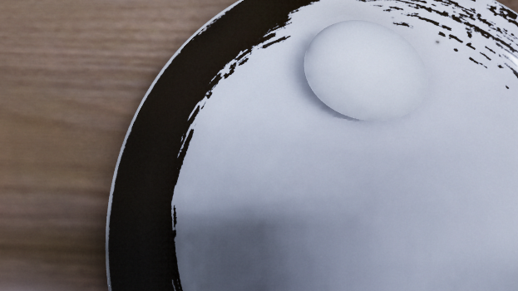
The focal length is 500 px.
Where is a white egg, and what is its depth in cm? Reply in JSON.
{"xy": [384, 65], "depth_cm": 20.6}
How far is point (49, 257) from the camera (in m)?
0.219
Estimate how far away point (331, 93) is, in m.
0.217
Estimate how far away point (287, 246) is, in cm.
22.8
